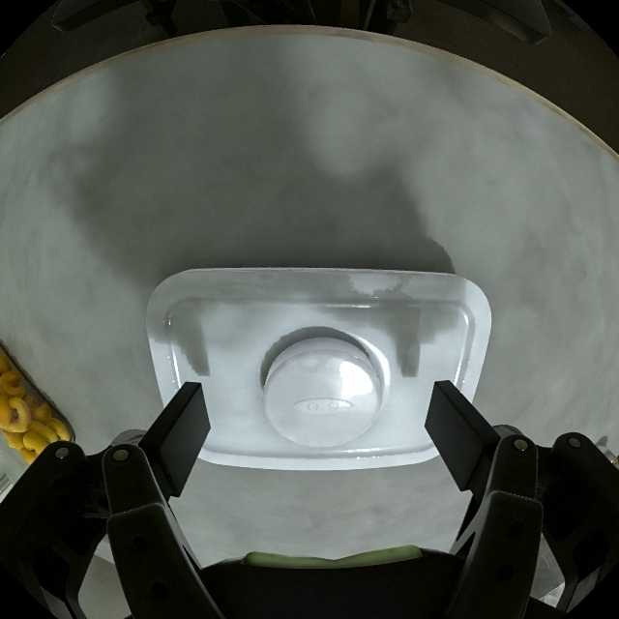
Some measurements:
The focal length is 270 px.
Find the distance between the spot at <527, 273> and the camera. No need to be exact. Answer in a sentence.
The range from the camera to the spot at <527, 273> is 13 cm.
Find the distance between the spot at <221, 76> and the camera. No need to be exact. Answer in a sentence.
The range from the camera to the spot at <221, 76> is 11 cm.
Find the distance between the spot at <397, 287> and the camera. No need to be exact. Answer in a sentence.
The range from the camera to the spot at <397, 287> is 10 cm.
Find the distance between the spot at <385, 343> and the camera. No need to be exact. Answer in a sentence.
The range from the camera to the spot at <385, 343> is 11 cm.
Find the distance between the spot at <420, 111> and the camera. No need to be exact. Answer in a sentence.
The range from the camera to the spot at <420, 111> is 11 cm.
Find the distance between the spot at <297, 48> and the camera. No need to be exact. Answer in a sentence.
The range from the camera to the spot at <297, 48> is 10 cm.
